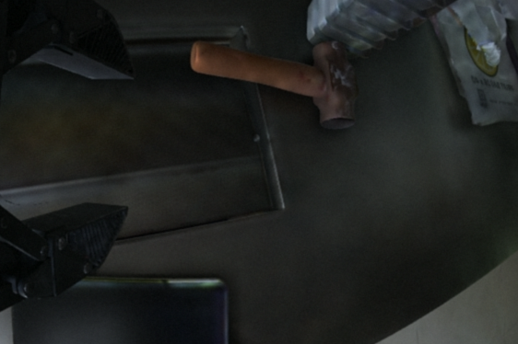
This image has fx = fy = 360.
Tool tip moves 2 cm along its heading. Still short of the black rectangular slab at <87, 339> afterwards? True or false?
False.
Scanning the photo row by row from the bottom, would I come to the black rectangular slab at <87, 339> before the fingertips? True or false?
True.
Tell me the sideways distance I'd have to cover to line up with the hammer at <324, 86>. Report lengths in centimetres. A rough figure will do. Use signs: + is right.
13
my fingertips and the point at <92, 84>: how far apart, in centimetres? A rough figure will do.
12
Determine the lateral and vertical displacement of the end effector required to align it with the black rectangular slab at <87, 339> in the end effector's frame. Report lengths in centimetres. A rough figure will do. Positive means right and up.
[-4, -13]
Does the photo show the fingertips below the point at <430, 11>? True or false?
True.
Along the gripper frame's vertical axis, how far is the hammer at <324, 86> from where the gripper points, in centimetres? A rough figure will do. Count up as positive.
5
